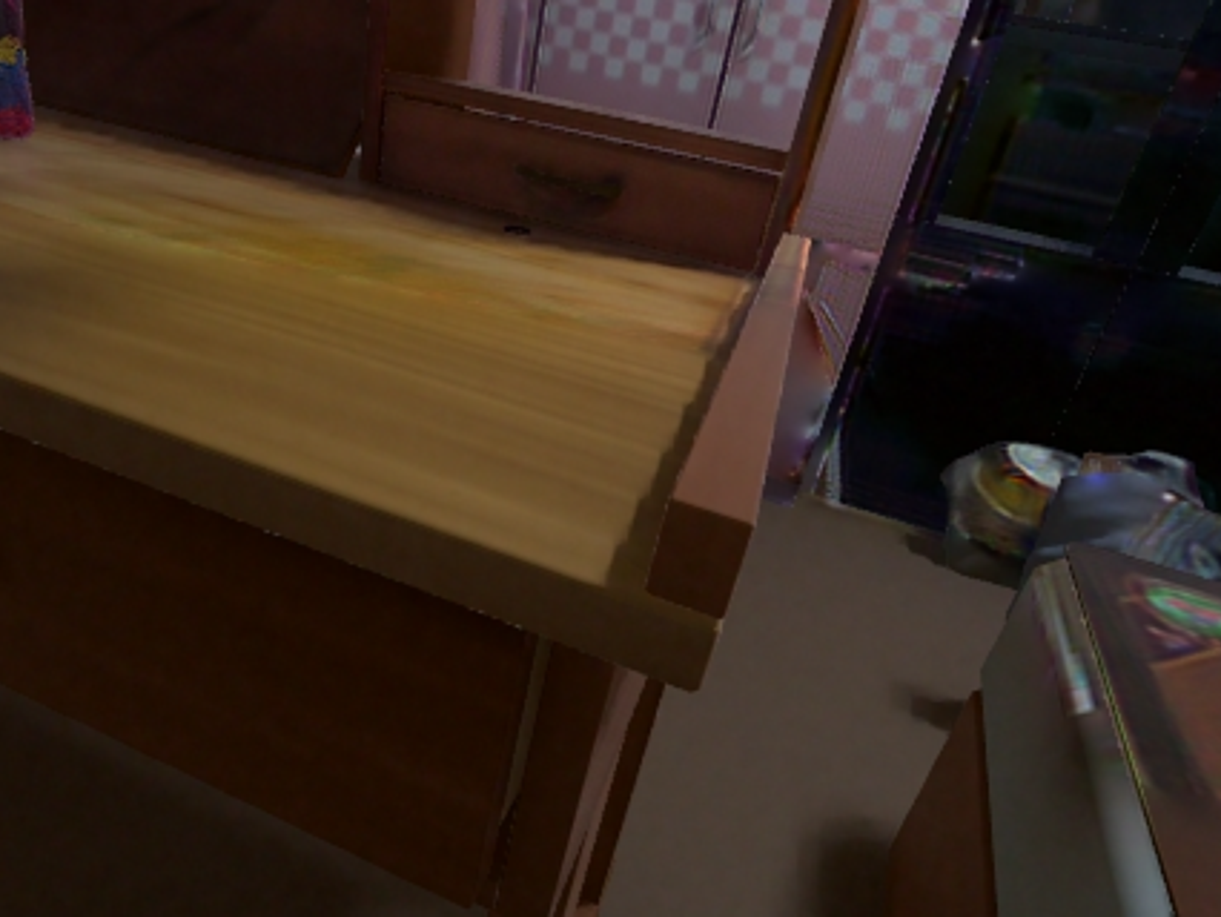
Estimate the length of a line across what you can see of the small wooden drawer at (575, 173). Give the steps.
Physical span ≈ 5.7 cm
Opposite edges: (564, 226), (584, 135)
Apparent span = √((584 - 564)² + (226 - 135)²) = 93 px
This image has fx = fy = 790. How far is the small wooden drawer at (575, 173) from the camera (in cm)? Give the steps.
Distance from the camera = focal length × physical span / apparent span = 790 × 5.7 / 93 = 48.4 cm
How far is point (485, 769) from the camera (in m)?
0.209
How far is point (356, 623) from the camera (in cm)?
20.6
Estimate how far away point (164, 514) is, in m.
0.216
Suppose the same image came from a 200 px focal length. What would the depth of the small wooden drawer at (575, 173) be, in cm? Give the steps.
Distance from the camera = focal length × physical span / apparent span = 200 × 5.7 / 93 = 12.3 cm
